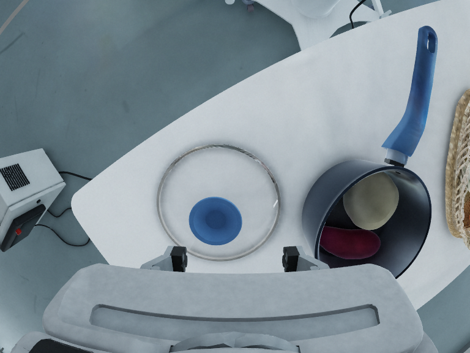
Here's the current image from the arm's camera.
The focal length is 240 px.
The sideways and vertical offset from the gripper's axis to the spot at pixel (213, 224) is 2.5 centimetres to the left and 1.5 centimetres down.
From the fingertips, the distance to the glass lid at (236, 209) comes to 8.0 centimetres.
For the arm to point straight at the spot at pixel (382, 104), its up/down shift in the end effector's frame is 13.7 centimetres up.
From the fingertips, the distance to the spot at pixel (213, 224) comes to 9.3 centimetres.
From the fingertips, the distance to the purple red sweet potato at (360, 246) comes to 20.5 centimetres.
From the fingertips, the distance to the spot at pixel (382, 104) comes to 28.6 centimetres.
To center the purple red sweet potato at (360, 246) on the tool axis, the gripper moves 17.3 centimetres to the right and 5.7 centimetres down.
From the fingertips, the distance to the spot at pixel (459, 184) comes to 39.7 centimetres.
